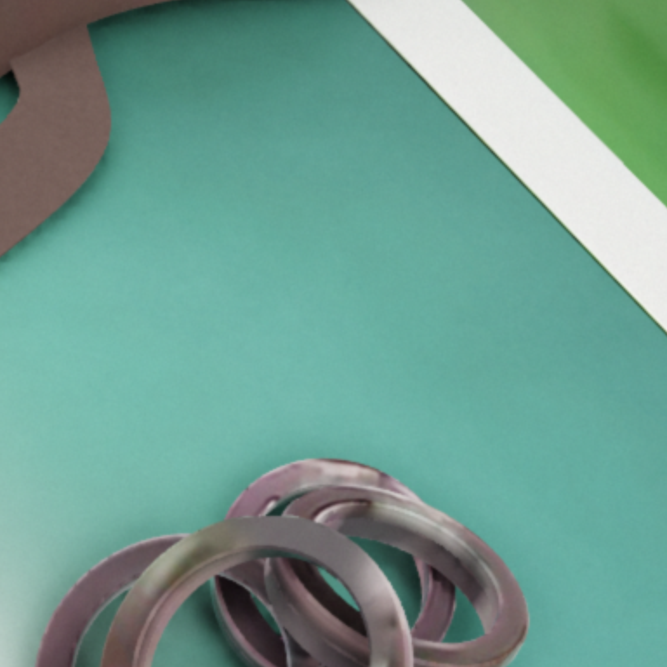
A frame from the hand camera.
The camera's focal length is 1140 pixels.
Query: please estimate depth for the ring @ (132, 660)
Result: approximately 8.1 inches
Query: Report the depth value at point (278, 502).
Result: approximately 10.4 inches
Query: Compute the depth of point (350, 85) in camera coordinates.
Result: approximately 14.2 inches
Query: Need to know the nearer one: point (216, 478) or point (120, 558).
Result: point (120, 558)
